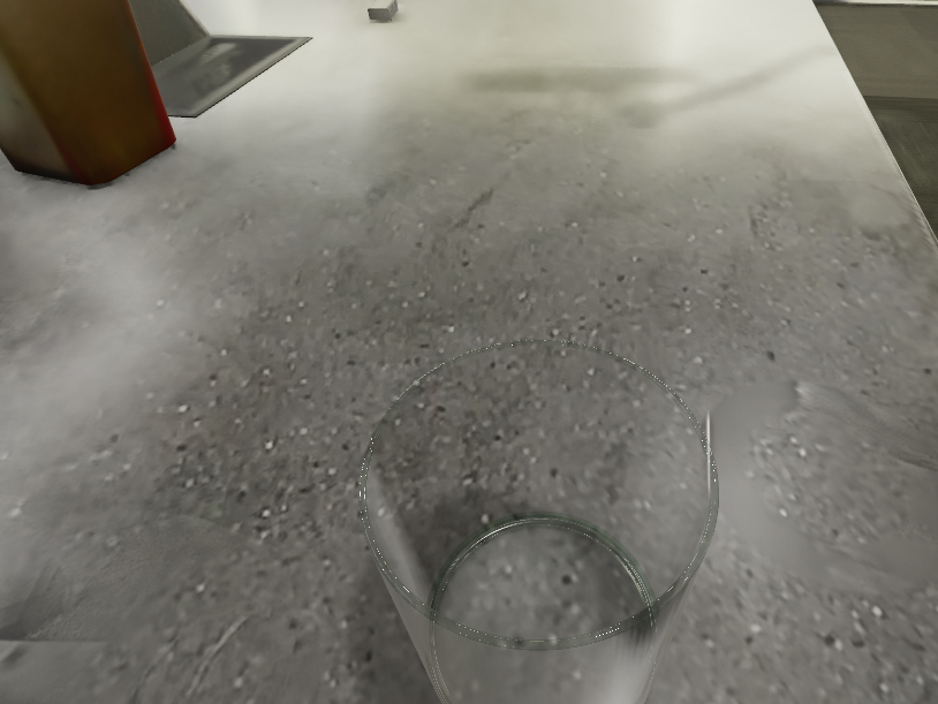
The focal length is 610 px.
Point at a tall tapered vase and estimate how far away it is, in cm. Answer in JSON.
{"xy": [6, 29], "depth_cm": 36.5}
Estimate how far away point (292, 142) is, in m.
0.486
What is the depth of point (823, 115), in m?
0.488
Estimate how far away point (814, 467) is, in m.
0.239
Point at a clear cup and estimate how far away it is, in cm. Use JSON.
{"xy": [594, 502], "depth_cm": 20.7}
